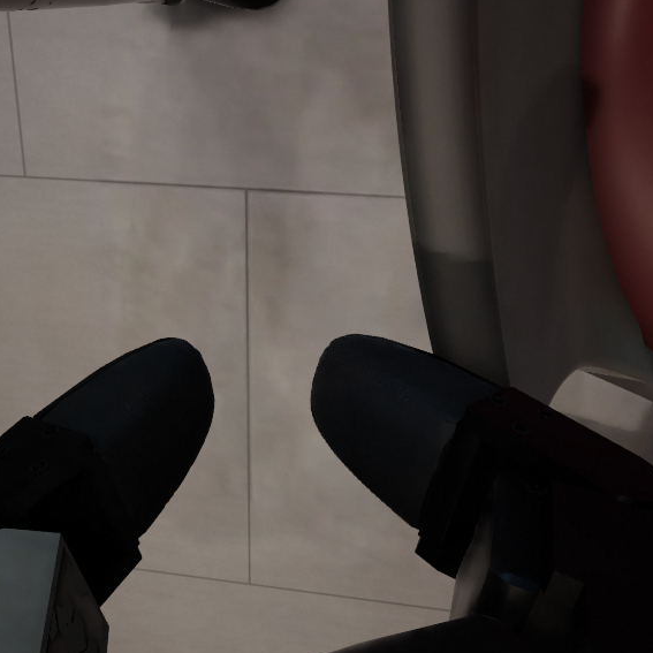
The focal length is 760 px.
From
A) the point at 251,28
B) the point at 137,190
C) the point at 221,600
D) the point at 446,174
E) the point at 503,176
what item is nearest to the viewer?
the point at 446,174

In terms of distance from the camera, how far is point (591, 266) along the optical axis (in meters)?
0.295

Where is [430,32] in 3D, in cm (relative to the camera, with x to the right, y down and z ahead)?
(1.4, -4.0, 10.3)

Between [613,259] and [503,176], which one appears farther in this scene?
[613,259]

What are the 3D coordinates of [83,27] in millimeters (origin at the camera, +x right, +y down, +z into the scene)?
(-294, -362, 922)

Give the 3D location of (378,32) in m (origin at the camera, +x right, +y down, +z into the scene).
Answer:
(0.059, -0.335, 0.868)

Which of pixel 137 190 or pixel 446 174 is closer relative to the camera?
pixel 446 174

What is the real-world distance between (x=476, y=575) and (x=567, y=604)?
1.2 cm

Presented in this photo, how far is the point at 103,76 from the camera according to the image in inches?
36.93

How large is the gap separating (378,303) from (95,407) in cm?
86.8

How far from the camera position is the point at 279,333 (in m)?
1.015

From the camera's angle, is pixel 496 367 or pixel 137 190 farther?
pixel 137 190

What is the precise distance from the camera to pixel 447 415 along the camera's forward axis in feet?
0.360

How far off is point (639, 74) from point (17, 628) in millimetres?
260

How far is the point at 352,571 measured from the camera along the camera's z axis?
1.124m

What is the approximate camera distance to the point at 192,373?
0.427 ft

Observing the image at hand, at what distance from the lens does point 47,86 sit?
95.4cm

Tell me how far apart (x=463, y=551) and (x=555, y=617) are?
0.034 meters

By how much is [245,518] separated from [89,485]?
1049mm

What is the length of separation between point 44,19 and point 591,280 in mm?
850

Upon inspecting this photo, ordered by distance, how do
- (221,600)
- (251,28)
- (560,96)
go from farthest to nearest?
(221,600)
(251,28)
(560,96)

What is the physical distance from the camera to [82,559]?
0.396 ft

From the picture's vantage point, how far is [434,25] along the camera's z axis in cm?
10.2
